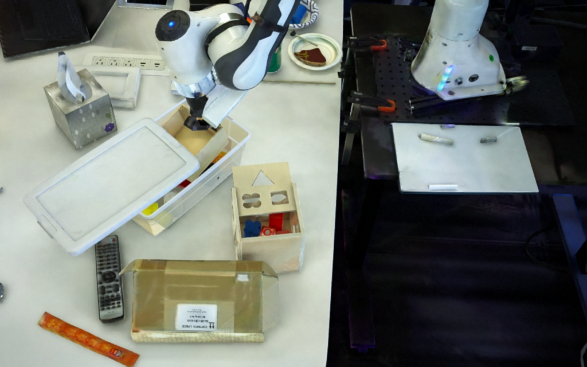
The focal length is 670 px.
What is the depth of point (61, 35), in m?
1.851
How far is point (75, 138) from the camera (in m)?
1.594
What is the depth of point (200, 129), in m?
1.452
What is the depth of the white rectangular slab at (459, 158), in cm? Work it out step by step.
Real size: about 29.9 cm
Edge pixels: (396, 158), (529, 160)
Size in pixels = sqrt((529 - 396)^2 + (160 - 158)^2) = 133 px
Distance = focal length * real size / size in pixels = 670 * 29.9 / 133 = 150.6 cm
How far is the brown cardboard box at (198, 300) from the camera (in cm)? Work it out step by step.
Real size: about 28.5 cm
Edge pixels: (132, 300), (279, 301)
Size in pixels = sqrt((279 - 132)^2 + (301 - 300)^2) = 147 px
Distance = focal length * real size / size in pixels = 670 * 28.5 / 147 = 129.9 cm
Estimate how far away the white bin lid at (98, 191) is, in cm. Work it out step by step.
Real size: about 33.7 cm
Edge pixels: (44, 230), (175, 139)
Size in pixels = sqrt((175 - 44)^2 + (230 - 139)^2) = 160 px
Distance = focal length * real size / size in pixels = 670 * 33.7 / 160 = 141.1 cm
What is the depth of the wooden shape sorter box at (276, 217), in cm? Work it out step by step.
Real size: about 14.8 cm
Edge pixels: (232, 222), (302, 215)
Size in pixels = sqrt((302 - 232)^2 + (222 - 215)^2) = 70 px
Distance = focal length * real size / size in pixels = 670 * 14.8 / 70 = 141.7 cm
